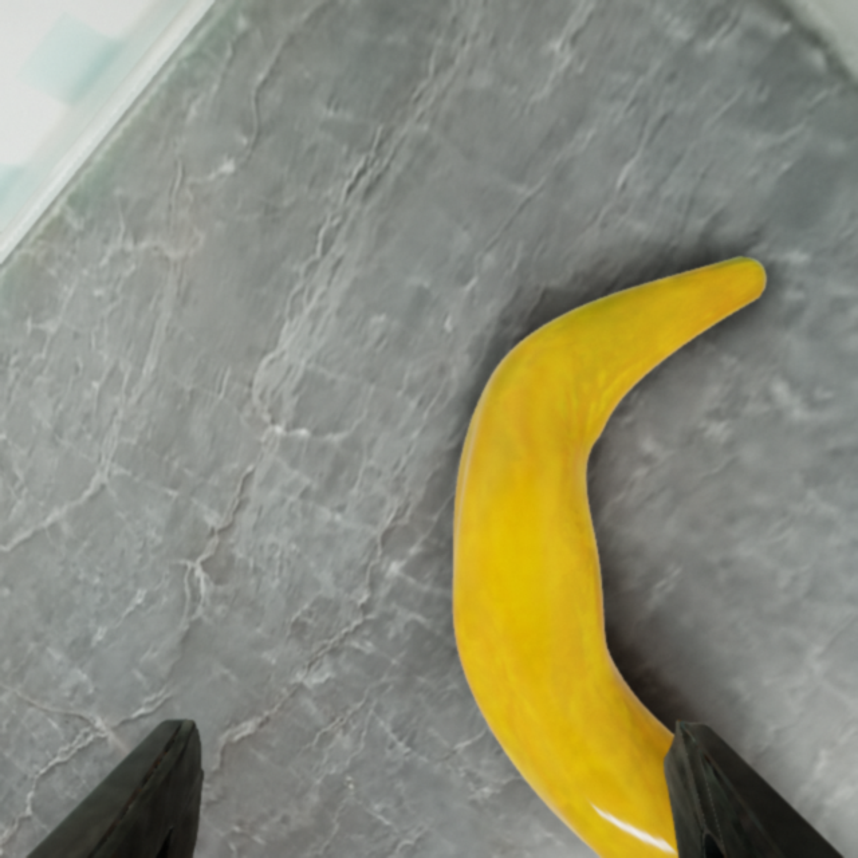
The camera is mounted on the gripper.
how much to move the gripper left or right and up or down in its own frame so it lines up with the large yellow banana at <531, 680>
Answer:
0.020 m right, 0.015 m down
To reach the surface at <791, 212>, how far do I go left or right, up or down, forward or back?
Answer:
0.083 m right, 0.070 m up, 0.086 m forward
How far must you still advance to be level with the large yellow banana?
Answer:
approximately 0.027 m
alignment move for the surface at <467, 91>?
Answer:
0.009 m right, 0.097 m up
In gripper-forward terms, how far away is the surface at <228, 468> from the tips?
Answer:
approximately 0.100 m
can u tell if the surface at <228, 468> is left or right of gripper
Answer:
left
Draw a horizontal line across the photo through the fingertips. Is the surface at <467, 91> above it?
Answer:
yes
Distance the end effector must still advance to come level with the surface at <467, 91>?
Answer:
approximately 0.120 m
